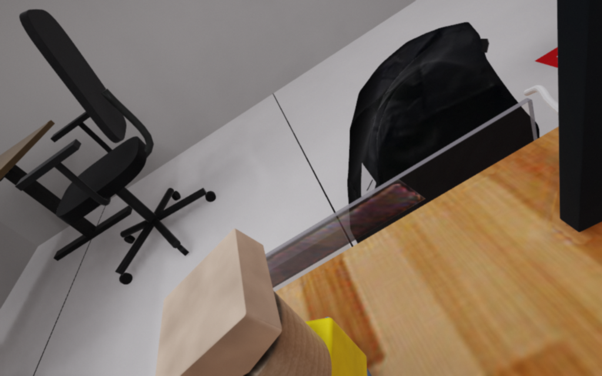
Input: How far off is the beige block located at (239, 299) from whoever took this picture? I need it in mm.
Output: The beige block located at (239, 299) sits about 74 millimetres away.
Input: How far off is the spot at pixel (500, 94) from whoever took this picture? I need it in mm.
Output: The spot at pixel (500, 94) sits about 776 millimetres away.
Input: How far off is the spot at pixel (569, 96) from whoever took this picture? I need it in mm.
Output: The spot at pixel (569, 96) sits about 112 millimetres away.
Input: How far off is the spot at pixel (361, 134) from whoever took this picture? I need it in mm.
Output: The spot at pixel (361, 134) sits about 1169 millimetres away.
Input: How far off is the spot at pixel (198, 251) from whoever took this picture? I need it in mm.
Output: The spot at pixel (198, 251) sits about 1690 millimetres away.
